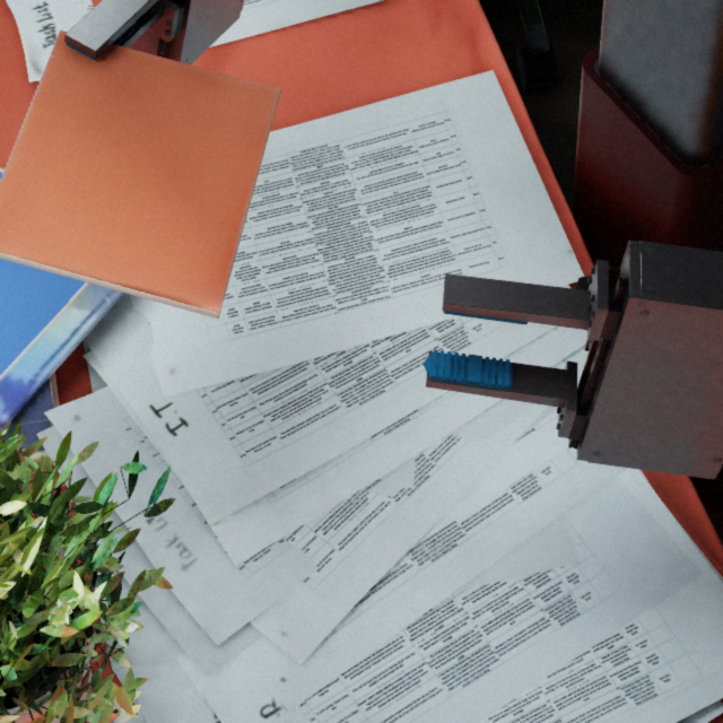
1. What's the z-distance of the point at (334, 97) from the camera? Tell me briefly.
I'd say 1.61 meters.
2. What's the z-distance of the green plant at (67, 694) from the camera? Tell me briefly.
I'd say 1.19 meters.
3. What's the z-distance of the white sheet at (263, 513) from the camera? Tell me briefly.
I'd say 1.41 meters.
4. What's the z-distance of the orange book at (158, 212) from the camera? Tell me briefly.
I'd say 1.13 meters.
